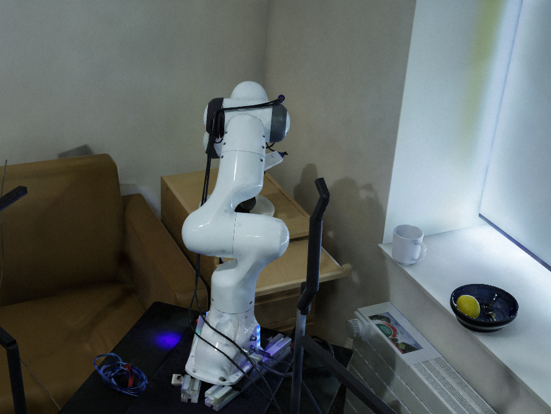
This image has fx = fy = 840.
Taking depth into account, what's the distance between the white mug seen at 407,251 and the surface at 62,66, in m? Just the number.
1.38
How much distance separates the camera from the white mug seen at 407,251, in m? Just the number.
2.58
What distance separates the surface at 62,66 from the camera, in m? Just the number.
2.98
